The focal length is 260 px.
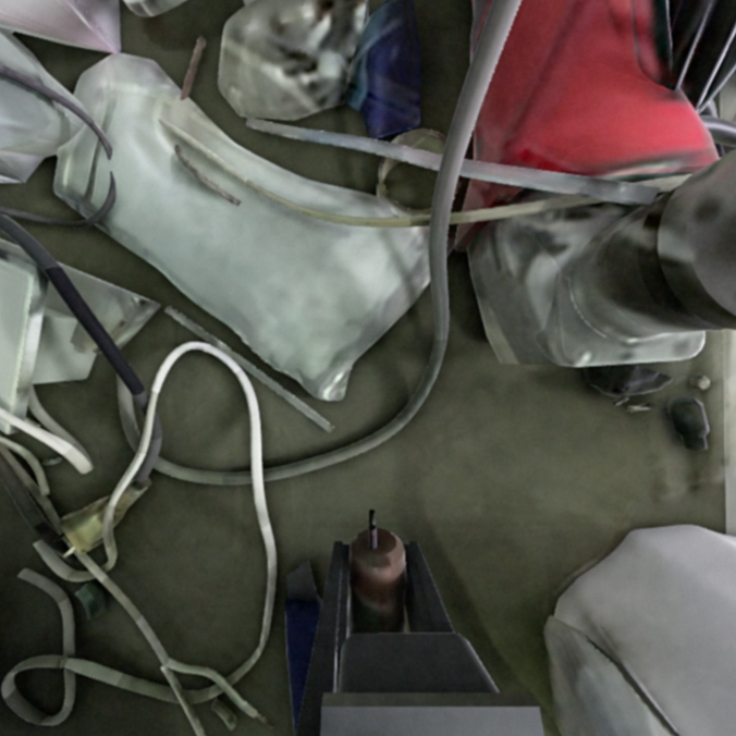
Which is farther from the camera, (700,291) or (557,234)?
(557,234)

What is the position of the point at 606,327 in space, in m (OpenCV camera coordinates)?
(0.084, -0.016, 0.098)

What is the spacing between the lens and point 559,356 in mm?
102

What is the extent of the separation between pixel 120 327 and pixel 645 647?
0.299 m

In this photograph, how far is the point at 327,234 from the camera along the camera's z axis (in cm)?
13.9

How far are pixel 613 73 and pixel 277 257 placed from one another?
0.489 feet

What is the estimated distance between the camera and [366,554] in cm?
10.4

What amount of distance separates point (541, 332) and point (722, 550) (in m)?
0.166

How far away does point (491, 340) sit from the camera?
5.49 inches

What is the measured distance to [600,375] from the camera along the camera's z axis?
6.05 inches

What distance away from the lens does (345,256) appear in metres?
0.138

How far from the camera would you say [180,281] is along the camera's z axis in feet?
0.483

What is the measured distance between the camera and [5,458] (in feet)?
0.493

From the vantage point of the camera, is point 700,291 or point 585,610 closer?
point 700,291

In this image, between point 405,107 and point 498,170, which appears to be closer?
point 498,170

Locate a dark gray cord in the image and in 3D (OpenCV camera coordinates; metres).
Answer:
(143, 401), at (-0.126, 0.017, 0.135)

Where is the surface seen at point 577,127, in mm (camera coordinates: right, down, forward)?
(70, -83, 90)

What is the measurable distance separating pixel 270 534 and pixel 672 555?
0.222 meters
